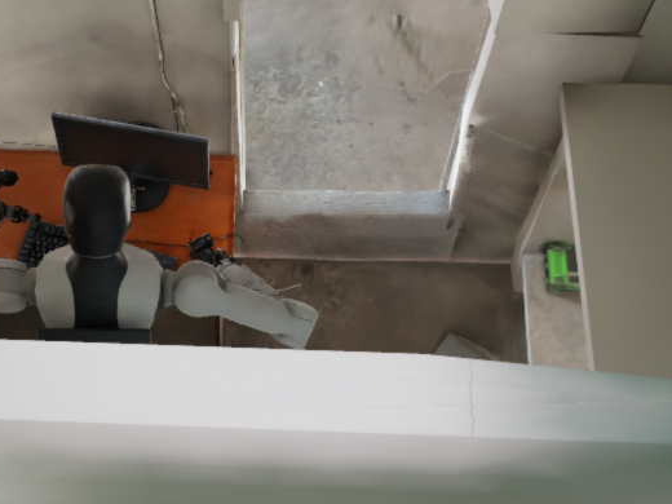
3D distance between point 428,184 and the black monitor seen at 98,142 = 1.59 m.
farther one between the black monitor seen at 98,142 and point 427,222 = Point 427,222.
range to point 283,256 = 4.66 m.
